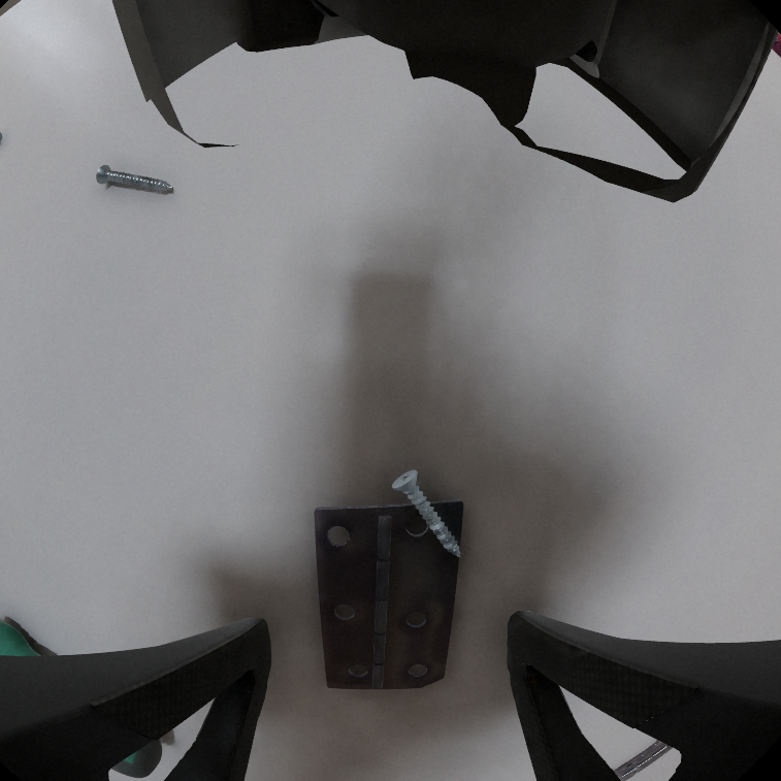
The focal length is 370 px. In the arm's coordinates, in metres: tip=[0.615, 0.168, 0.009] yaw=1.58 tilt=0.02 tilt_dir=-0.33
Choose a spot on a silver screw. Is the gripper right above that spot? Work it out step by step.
Silver screw: pixel (120, 176)
Spot straight below the gripper: (388, 617)
Offset right in the picture ~ -0.082 m
Offset up in the picture ~ 0.127 m
Picture right, in the arm's axes = (cos(yaw), sin(yaw)) = (cos(1.58), sin(1.58)) = (-0.009, 1.000)
Picture up, in the arm's axes = (-sin(yaw), cos(yaw)) = (-1.000, -0.009)
Move = offset right * picture right + offset up * picture up = -0.082 * (-0.009, 1.000) + 0.127 * (-1.000, -0.009) = (-0.126, -0.083) m
Target = tip + move = (0.615, 0.168) + (-0.126, -0.083) = (0.489, 0.085) m
Distance to move = sqrt((-0.126)**2 + (-0.083)**2) = 0.151 m
Lined up (within 0.02 m)? 0.151 >= 0.02, so no
